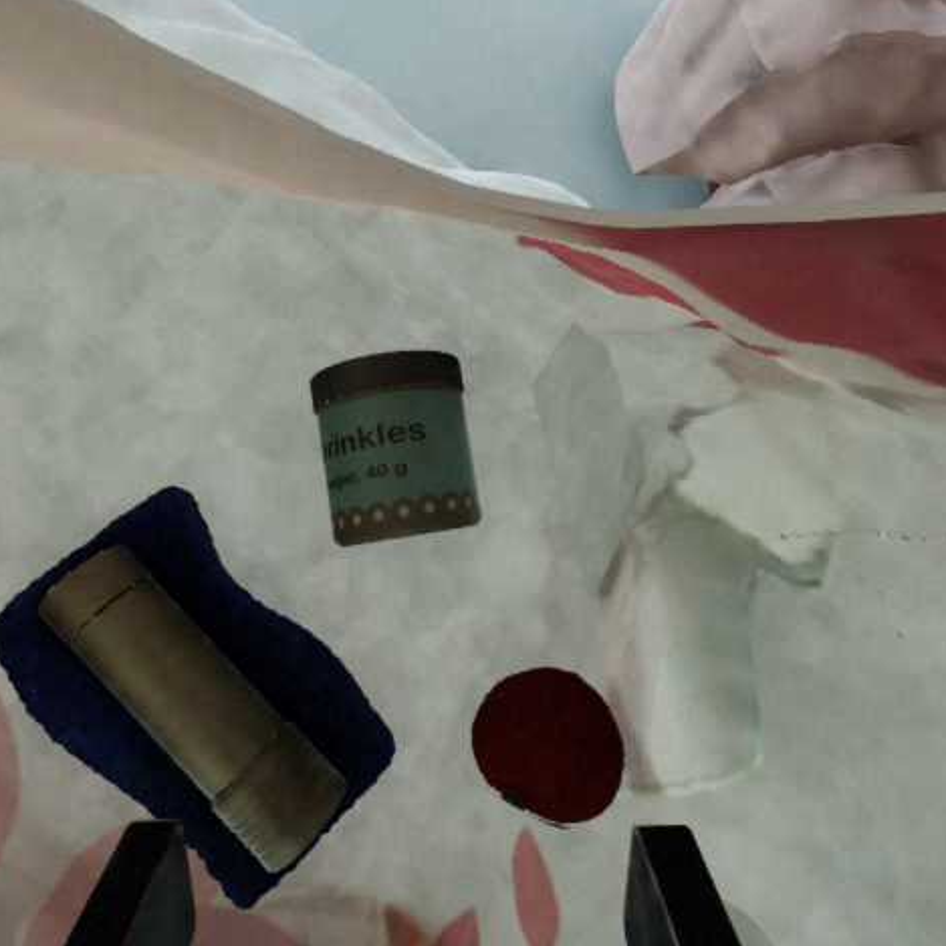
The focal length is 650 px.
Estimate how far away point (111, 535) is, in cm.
19.1
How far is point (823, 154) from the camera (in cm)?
21.4
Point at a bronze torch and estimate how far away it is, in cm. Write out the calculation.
Pixel: (289, 799)
Edge pixels: (72, 570), (316, 836)
Apparent size = √((316 - 72)² + (836 - 570)²) = 361 px
Real size ≈ 9.1 cm
Depth = focal length · real size / apparent size = 650 · 9.1 / 361 = 16.4 cm
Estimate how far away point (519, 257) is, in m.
0.142
